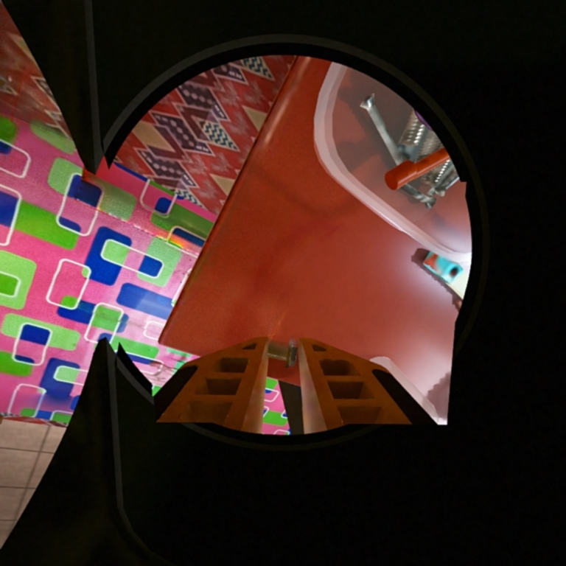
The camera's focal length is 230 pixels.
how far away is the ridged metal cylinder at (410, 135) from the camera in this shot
0.113 m
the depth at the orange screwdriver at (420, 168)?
0.113 m
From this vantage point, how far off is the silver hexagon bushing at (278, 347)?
0.101 m
